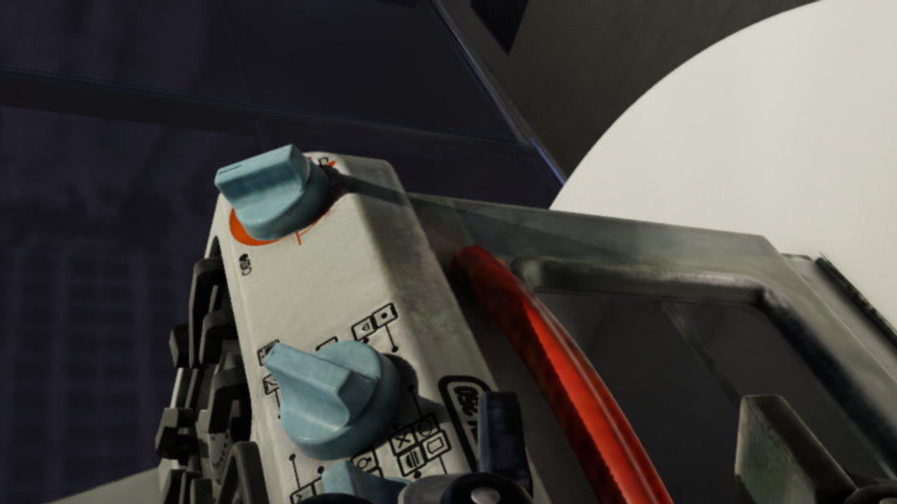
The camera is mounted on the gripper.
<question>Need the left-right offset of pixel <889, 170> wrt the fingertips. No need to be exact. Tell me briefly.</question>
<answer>Maybe 22cm to the right.</answer>
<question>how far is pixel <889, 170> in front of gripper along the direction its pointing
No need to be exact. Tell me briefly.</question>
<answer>Still 38cm.</answer>
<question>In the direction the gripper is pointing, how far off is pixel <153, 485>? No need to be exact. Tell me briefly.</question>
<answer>Close to 30cm.</answer>
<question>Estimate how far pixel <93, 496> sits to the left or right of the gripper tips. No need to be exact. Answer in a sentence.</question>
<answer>It comes to 23cm to the left.</answer>
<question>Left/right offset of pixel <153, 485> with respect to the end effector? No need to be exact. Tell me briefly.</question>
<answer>For pixel <153, 485>: 20cm to the left.</answer>
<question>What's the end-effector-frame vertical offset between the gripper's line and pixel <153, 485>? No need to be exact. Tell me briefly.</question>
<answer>About 18cm down.</answer>
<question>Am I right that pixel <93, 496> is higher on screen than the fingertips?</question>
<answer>No.</answer>
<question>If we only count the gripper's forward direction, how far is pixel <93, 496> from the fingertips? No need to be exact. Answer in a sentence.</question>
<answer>I'd say 30cm.</answer>
